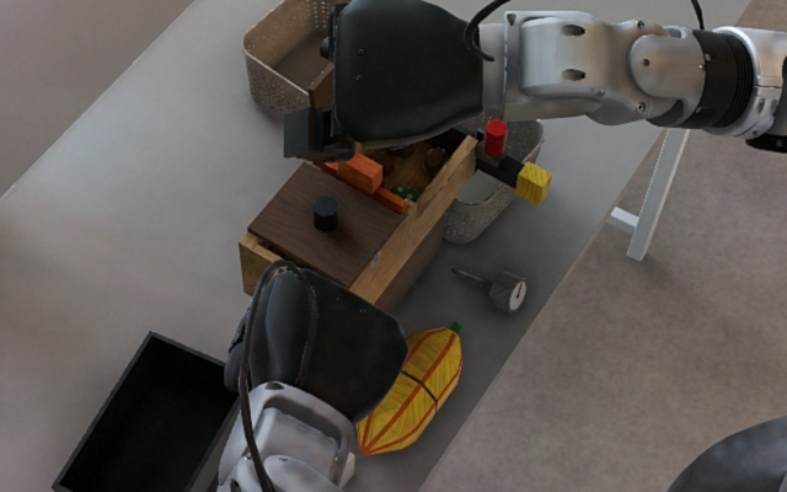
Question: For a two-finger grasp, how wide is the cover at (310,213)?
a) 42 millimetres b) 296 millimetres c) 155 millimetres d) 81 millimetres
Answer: d) 81 millimetres

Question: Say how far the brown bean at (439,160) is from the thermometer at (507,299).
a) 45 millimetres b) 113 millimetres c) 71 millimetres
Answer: b) 113 millimetres

